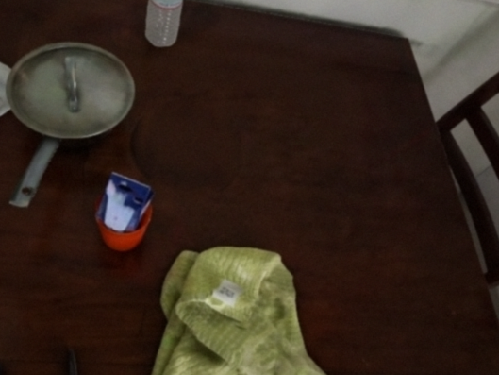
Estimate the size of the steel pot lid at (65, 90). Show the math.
Real size ≈ 19.4 cm
Edges: (5, 90), (134, 90)
Size in pixels = 134 − 5 = 129 px
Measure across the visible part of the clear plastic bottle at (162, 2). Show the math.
Real size ≈ 5.9 cm
Edges: (149, 0), (181, 5)
Size in pixels = √((181 − 149)² + (5 − 0)²) = 32 px
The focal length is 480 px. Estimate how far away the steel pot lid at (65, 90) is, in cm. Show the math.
Depth = focal length × real size ÷ size in pixels = 480 × 19.4 ÷ 129 = 72.2 cm
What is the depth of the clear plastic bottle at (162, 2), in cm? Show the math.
Depth = focal length × real size ÷ size in pixels = 480 × 5.9 ÷ 32 = 88.5 cm
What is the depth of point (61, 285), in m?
0.670
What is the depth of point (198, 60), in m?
0.949
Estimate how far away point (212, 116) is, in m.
0.881
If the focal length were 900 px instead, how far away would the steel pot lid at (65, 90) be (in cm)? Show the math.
Depth = focal length × real size ÷ size in pixels = 900 × 19.4 ÷ 129 = 135.3 cm
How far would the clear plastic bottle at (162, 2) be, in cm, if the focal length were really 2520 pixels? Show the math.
Depth = focal length × real size ÷ size in pixels = 2520 × 5.9 ÷ 32 = 464.6 cm
